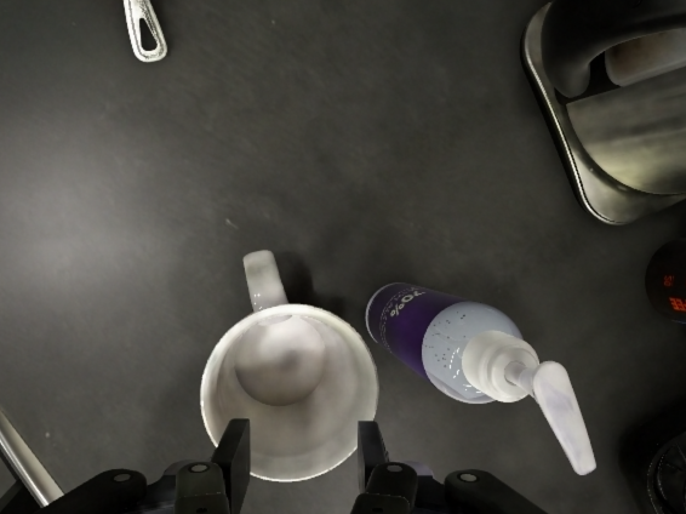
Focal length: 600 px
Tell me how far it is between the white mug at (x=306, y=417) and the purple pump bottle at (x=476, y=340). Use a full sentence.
The white mug at (x=306, y=417) and the purple pump bottle at (x=476, y=340) are 16.0 cm apart.
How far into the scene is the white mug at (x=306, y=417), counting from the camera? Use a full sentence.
The depth of the white mug at (x=306, y=417) is 37.6 cm.
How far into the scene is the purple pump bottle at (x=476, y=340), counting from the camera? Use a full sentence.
The purple pump bottle at (x=476, y=340) appears at a camera distance of 25.5 cm.
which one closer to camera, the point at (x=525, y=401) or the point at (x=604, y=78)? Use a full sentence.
Comparing the point at (x=525, y=401) and the point at (x=604, y=78), the smaller distance from the camera belongs to the point at (x=604, y=78).
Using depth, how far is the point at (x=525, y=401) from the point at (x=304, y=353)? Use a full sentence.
The Euclidean distance from the point at (x=525, y=401) to the point at (x=304, y=353) measures 16.7 cm.
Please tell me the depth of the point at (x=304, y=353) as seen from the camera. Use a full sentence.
As far as I can tell, the point at (x=304, y=353) is 39.5 cm from the camera.
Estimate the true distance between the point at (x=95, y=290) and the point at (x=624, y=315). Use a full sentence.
The actual distance between the point at (x=95, y=290) and the point at (x=624, y=315) is close to 37.5 cm.
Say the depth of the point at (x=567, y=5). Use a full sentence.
The distance between the camera and the point at (x=567, y=5) comes out to 27.4 cm.
